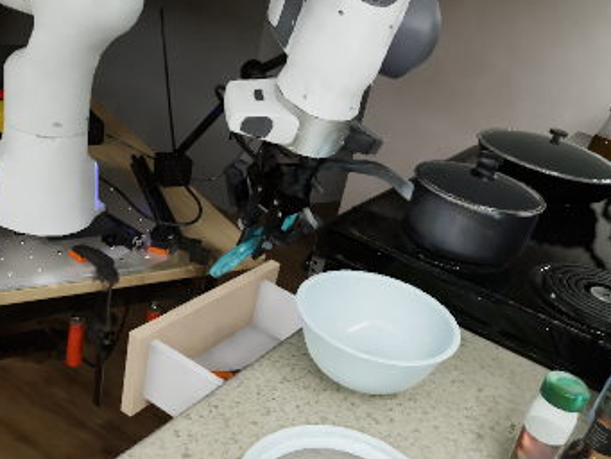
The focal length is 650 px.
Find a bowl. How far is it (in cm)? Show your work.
Position in the image: (391, 325)
Edges: (305, 332), (460, 332)
Apparent span = 460 - 305 = 155 px
Actual span ≈ 17.2 cm
Distance from the camera = focal length · actual span / apparent span = 650 · 17.2 / 155 = 72.1 cm
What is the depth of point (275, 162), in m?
0.693
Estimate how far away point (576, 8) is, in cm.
207.1
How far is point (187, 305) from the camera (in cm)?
87.8
